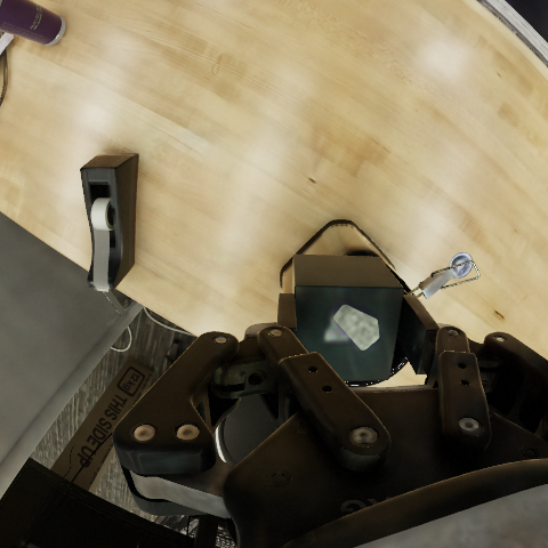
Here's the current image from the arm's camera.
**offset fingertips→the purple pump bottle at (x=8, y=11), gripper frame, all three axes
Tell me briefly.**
Travel 0.318 m left, 0.258 m up and 0.150 m forward.

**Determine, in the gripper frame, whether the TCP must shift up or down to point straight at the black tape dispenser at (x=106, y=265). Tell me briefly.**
It's down in the gripper's frame.

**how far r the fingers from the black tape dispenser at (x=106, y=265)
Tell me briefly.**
I estimate 0.314 m.

